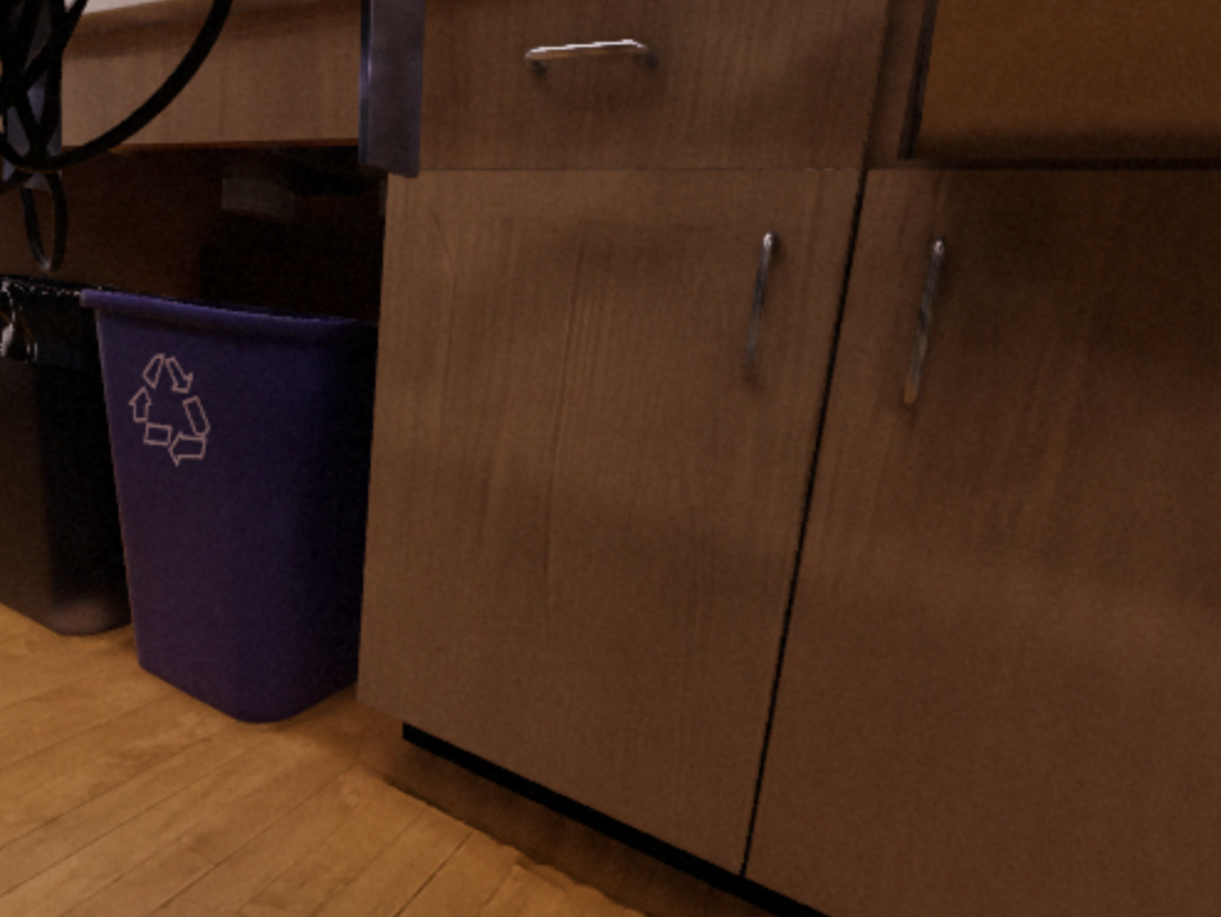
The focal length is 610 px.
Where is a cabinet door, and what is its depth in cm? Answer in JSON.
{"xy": [569, 367], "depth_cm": 52.4}
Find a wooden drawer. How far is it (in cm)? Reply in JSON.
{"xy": [671, 28], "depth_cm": 46.3}
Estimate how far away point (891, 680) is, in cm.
44.2
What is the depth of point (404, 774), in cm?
69.8
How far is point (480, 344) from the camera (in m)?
0.560
